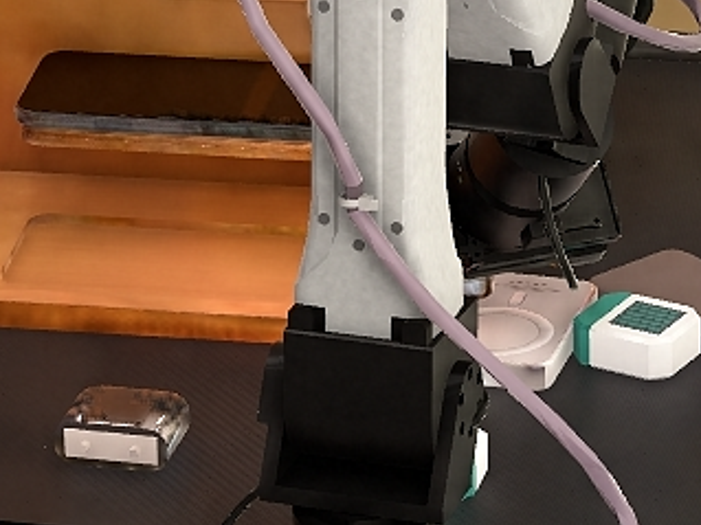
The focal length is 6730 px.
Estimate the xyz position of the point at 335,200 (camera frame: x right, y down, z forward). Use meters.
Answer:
(-0.006, -0.026, 2.805)

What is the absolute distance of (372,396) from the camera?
2826 mm

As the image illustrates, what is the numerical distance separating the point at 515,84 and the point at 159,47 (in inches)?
15.86

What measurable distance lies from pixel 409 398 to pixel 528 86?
0.19 m

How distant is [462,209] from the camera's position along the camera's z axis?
3100mm

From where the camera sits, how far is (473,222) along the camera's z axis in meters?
3.10

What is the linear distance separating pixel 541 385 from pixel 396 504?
0.32 meters

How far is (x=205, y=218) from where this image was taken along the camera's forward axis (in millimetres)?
3297

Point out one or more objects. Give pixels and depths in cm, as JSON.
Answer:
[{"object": "white teal block", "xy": [653, 324], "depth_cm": 315.7}, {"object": "black phone", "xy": [139, 88], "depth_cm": 327.3}]

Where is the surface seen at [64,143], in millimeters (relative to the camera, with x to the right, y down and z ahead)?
(-138, -57, 3251)

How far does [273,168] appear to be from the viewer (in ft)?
10.91

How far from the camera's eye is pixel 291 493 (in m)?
2.85

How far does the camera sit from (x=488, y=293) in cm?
320.1

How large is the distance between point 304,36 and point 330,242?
0.49 metres

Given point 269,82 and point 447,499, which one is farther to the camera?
point 269,82

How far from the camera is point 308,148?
127.12 inches

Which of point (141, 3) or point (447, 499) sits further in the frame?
point (141, 3)
